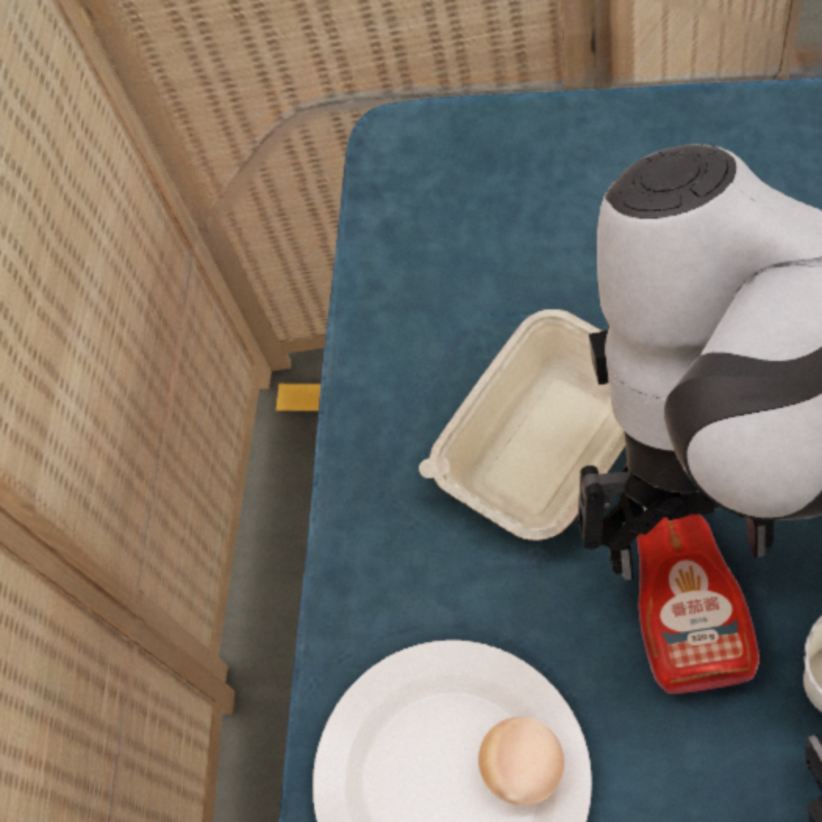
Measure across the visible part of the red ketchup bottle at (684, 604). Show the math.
Actual size ≈ 7.8 cm
Opposite edges: (639, 616), (742, 590)
Size in pixels = sqrt((742 - 639)^2 + (616 - 590)^2) = 106 px
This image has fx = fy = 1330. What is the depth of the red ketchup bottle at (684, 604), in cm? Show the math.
Distance = focal length * actual size / size in pixels = 1330 * 7.8 / 106 = 97.9 cm
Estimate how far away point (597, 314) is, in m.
1.140
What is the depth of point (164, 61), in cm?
139.5
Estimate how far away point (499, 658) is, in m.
1.008
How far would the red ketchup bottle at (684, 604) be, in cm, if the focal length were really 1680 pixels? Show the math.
Distance = focal length * actual size / size in pixels = 1680 * 7.8 / 106 = 123.6 cm
